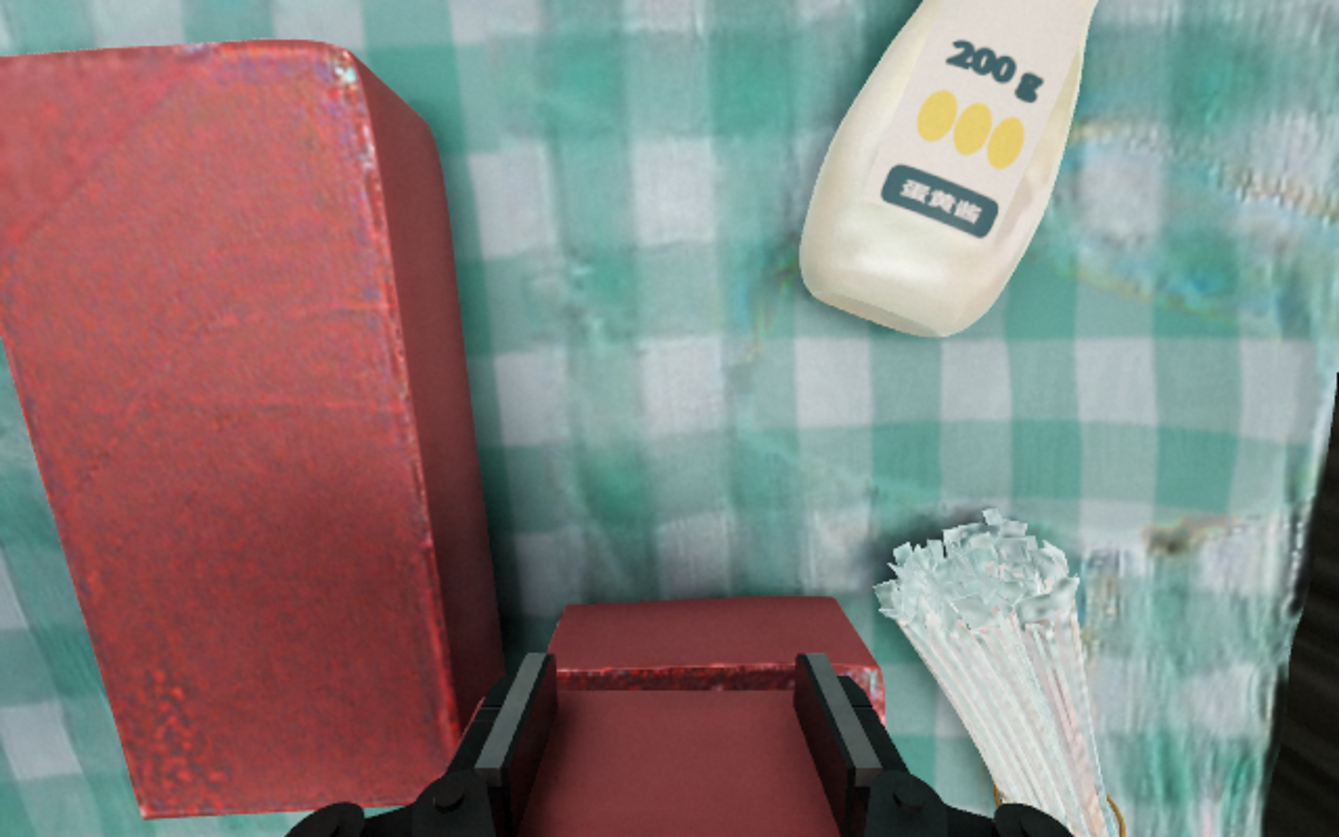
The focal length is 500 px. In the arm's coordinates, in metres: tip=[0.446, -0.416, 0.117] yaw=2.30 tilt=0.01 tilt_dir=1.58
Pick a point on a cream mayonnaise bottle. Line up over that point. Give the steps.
Cream mayonnaise bottle: at (957, 185)
Where the gripper would land: (672, 561)
Offset right in the image ≈ 0.080 m
Offset up in the image ≈ 0.133 m
Image right, in the arm's axes = (cos(yaw), sin(yaw)) = (cos(2.30), sin(2.30)) = (-0.666, 0.746)
Image up, in the arm's axes = (-sin(yaw), cos(yaw)) = (-0.746, -0.666)
Move = offset right × image right + offset up × image up = 0.080 × (-0.666, 0.746) + 0.133 × (-0.746, -0.666) = (-0.152, -0.029) m
Target = tip + move = (0.446, -0.416) + (-0.152, -0.029) = (0.294, -0.445) m
Length of the move = √((-0.152)² + (-0.029)²) = 0.155 m
Lined up before the move (within 0.02 m)? 0.155 ≥ 0.02, so no
